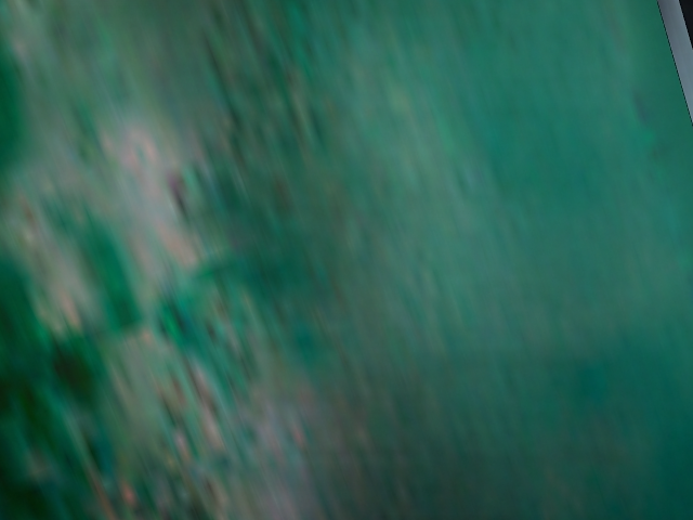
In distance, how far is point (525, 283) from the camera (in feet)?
0.366

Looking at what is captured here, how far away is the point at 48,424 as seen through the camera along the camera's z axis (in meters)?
0.113

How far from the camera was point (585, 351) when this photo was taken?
0.372 feet

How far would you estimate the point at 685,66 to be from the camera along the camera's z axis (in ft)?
0.354

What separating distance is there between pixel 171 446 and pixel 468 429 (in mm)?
38

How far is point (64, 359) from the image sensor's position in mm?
111

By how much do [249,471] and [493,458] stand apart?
0.102 ft

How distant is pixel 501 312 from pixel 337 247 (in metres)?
0.022

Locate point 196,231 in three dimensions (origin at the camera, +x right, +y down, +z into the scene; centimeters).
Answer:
(-1.8, -0.3, 10.9)

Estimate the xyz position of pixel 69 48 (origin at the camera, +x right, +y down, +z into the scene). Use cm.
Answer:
(-3.2, -2.5, 10.5)

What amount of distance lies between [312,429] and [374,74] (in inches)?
1.76

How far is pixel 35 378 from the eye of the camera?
11.1 cm

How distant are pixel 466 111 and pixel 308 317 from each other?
0.032m

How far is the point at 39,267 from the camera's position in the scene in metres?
0.109

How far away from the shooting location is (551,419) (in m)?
0.115

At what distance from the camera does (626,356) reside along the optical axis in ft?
0.373

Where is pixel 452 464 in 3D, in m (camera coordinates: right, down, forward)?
(0.014, 0.026, 0.115)
